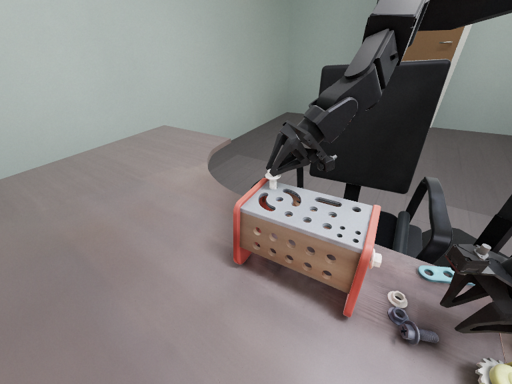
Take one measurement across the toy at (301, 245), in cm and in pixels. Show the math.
Actual span ≈ 24.2 cm
Endpoints: (233, 229), (369, 262)
Apparent span = sqrt((369 - 233)^2 + (262 - 229)^2) = 140 px
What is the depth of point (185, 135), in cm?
128.8
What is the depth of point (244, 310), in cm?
40.8
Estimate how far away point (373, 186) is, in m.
1.007
